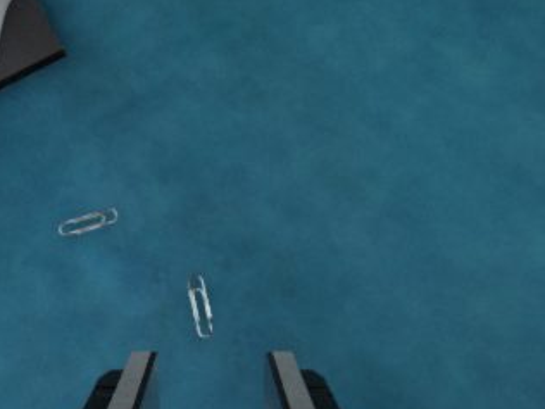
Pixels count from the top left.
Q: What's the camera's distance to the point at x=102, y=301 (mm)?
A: 267 mm
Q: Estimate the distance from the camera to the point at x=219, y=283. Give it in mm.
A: 270 mm
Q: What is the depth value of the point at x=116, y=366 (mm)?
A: 259 mm
